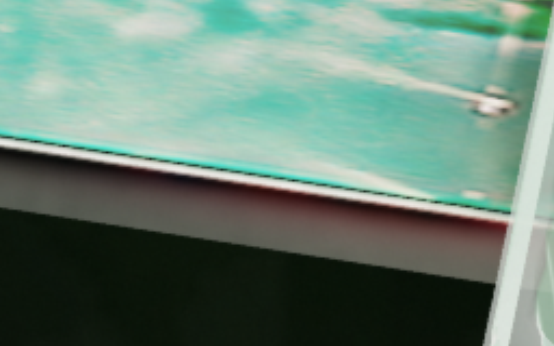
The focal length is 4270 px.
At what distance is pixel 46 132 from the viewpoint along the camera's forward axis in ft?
3.547

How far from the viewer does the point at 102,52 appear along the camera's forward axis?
1.099 metres

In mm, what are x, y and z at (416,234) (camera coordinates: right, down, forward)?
(35, 15, 1064)

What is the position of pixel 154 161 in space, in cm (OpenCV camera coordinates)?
(-3.1, -0.3, 107.3)

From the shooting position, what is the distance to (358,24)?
1.100m

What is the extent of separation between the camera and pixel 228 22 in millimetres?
1103

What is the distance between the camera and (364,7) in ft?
3.622

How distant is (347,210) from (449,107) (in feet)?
0.130

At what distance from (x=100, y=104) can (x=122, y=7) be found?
3.5cm

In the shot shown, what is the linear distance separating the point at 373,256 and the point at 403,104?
0.039 meters

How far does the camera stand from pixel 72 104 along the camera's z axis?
108.7cm

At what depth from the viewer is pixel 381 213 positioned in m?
1.061

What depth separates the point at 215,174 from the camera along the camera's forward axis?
42.05 inches

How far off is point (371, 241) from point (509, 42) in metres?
0.066

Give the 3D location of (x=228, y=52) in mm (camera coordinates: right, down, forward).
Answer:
(-12, -31, 1096)

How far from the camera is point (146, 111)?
1.084 m
